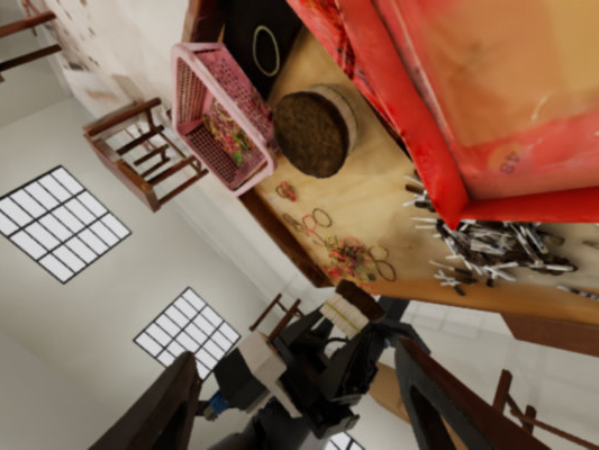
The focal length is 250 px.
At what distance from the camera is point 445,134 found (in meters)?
0.161

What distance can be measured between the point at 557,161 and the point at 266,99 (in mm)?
274

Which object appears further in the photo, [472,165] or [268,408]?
[268,408]

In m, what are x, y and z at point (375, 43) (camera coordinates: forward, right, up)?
(0.140, 0.042, 0.101)

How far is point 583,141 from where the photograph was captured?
4.94 inches

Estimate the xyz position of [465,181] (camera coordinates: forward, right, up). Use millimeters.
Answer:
(171, 111, 29)

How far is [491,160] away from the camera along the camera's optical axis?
6.07 inches

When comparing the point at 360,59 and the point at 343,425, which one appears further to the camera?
the point at 343,425

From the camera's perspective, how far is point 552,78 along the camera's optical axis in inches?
4.69

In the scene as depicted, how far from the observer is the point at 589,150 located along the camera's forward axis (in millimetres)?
126

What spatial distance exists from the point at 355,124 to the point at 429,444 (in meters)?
0.242

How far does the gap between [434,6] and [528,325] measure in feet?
3.012

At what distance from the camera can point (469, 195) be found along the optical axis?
0.175m

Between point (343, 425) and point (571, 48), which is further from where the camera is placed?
point (343, 425)

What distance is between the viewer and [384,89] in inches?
5.60

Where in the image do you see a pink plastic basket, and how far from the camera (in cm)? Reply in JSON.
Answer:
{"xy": [215, 92], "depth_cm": 25.3}

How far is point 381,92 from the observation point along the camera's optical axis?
0.463 feet

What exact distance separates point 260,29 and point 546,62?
0.233 metres
